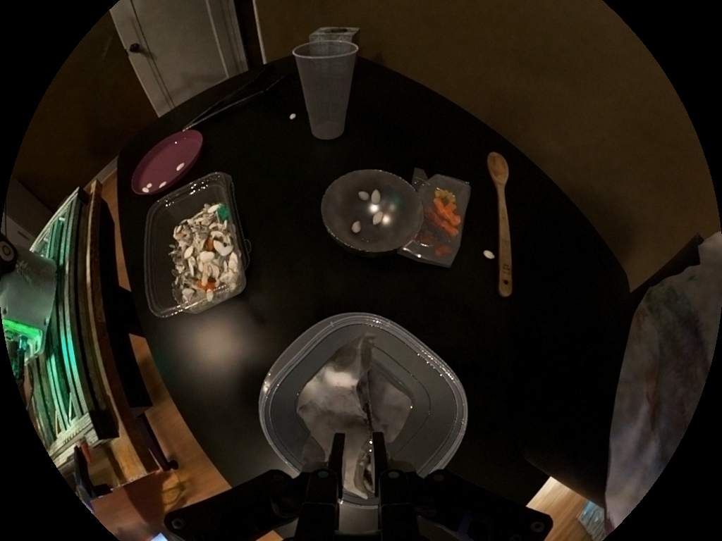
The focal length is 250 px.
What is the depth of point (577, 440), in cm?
12.3
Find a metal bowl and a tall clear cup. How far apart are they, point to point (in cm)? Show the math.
Metal bowl: pixel (339, 195), depth ≈ 31.8 cm
Tall clear cup: pixel (324, 76), depth ≈ 27.8 cm
Difference across the image ≈ 17.9 cm
Depth difference = 31.8 − 27.8 = 4.0 cm
Total distance = √(difference across the image² + depth difference²) = √(17.9² + 4.0²) = 18.3 cm
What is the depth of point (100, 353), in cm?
19.4
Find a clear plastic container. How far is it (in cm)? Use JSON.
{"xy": [166, 305], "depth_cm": 23.3}
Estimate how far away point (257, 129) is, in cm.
42.6
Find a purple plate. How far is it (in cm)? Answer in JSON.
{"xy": [168, 157], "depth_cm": 39.1}
